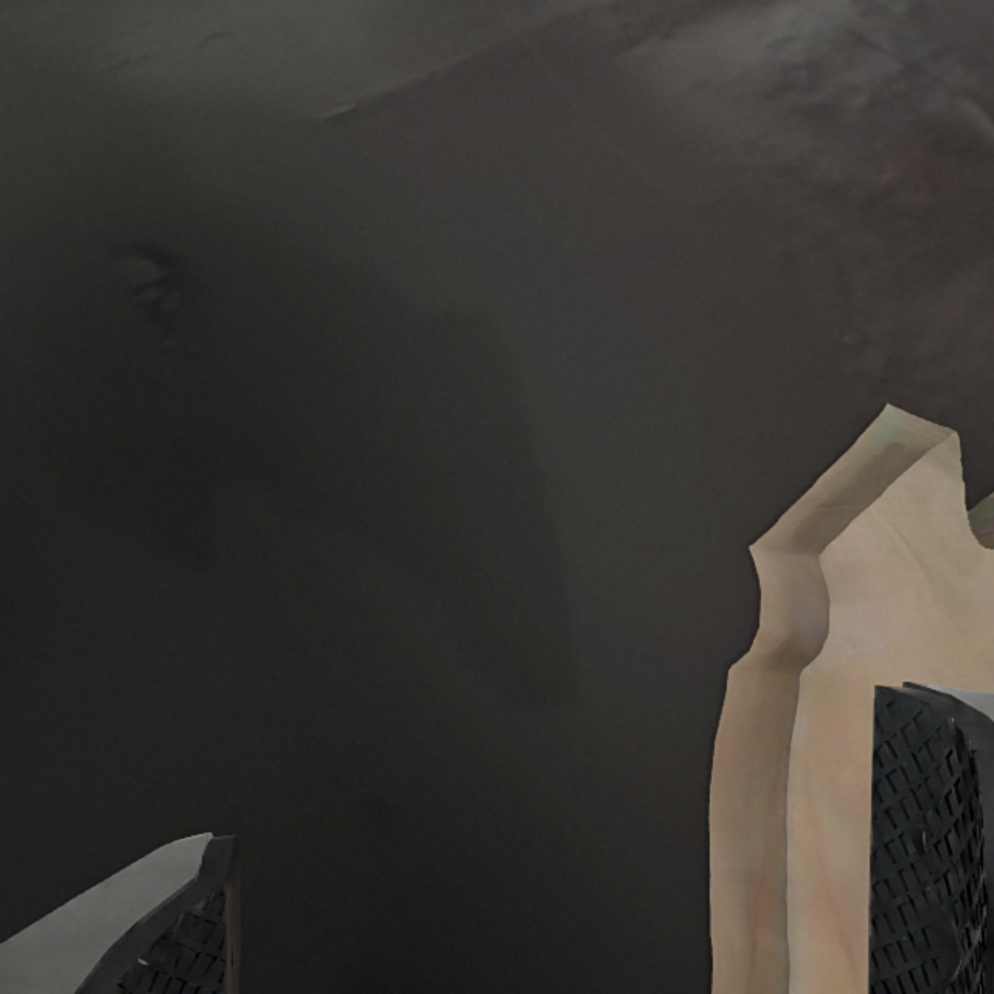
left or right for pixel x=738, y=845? right
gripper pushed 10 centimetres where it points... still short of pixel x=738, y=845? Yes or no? No.
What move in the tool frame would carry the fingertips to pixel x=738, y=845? 3.0 centimetres right / 2.0 centimetres down / 5.2 centimetres forward.
